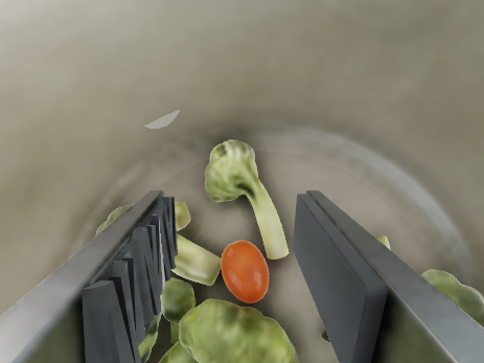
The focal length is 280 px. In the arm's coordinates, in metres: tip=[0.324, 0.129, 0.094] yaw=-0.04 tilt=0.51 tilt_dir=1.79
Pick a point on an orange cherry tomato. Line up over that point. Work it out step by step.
Orange cherry tomato: at (242, 259)
Spot straight below the gripper: (253, 234)
Gap right in the image ~ -0.003 m
Gap up in the image ~ -0.013 m
Image right, in the arm's axes = (cos(yaw), sin(yaw)) = (cos(-0.04), sin(-0.04)) = (0.999, -0.040)
Image up, in the arm's axes = (-sin(yaw), cos(yaw)) = (0.040, 0.999)
Move = gap right * image right + gap up * image up = -0.003 * (0.999, -0.040) + (-0.013) * (0.040, 0.999) = (-0.004, -0.013) m
New position = tip + move = (0.324, 0.129) + (-0.004, -0.013) = (0.320, 0.116) m
Length of the move = sqrt((-0.004)**2 + (-0.013)**2) = 0.014 m
Lined up to begin with (within 0.02 m)? 0.014 < 0.02, so yes
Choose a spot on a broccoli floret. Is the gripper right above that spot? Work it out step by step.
Broccoli floret: at (223, 174)
Spot straight below the gripper: (253, 234)
Gap right in the image ~ -0.012 m
Gap up in the image ~ 0.028 m
Image right, in the arm's axes = (cos(yaw), sin(yaw)) = (cos(-0.04), sin(-0.04)) = (0.999, -0.040)
Image up, in the arm's axes = (-sin(yaw), cos(yaw)) = (0.040, 0.999)
Move = gap right * image right + gap up * image up = -0.012 * (0.999, -0.040) + 0.028 * (0.040, 0.999) = (-0.011, 0.028) m
New position = tip + move = (0.324, 0.129) + (-0.011, 0.028) = (0.313, 0.157) m
Length of the move = sqrt((-0.011)**2 + 0.028**2) = 0.030 m
Lined up (within 0.02 m)? 0.030 >= 0.02, so no
